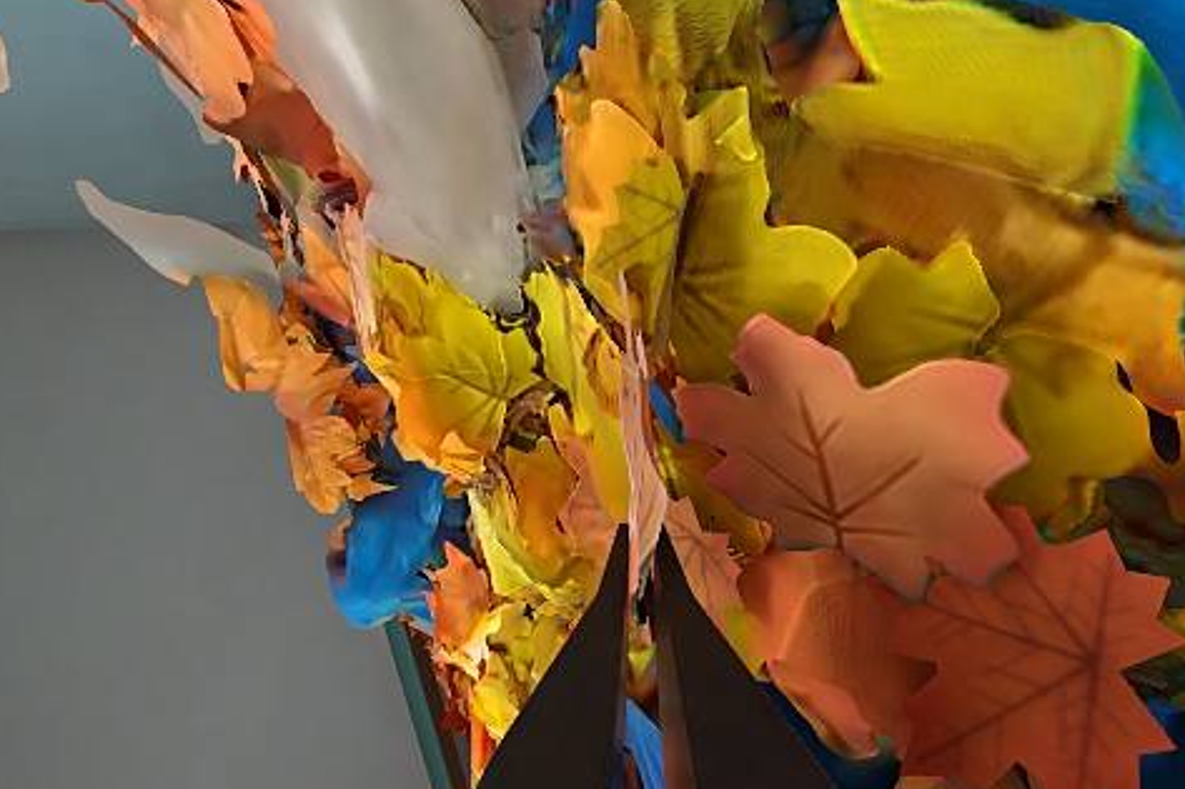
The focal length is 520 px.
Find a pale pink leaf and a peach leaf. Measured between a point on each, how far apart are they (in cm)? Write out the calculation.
Pale pink leaf: at (652, 497), depth ~ 12.0 cm
Peach leaf: at (938, 459), depth ~ 12.1 cm
Gap in the image plane ~ 6.8 cm
Depth gap = 12.1 - 12.0 = 0.1 cm
Straight-line distance = sqrt(gap in the image plane**2 + depth gap**2) = sqrt(6.8**2 + 0.1**2) = 6.8 cm
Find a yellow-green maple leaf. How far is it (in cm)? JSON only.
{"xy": [657, 241], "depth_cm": 15.1}
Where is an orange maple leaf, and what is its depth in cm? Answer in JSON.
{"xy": [1086, 617], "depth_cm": 11.0}
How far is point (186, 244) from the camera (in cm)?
28.3
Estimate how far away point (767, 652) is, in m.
0.206
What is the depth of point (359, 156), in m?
0.192
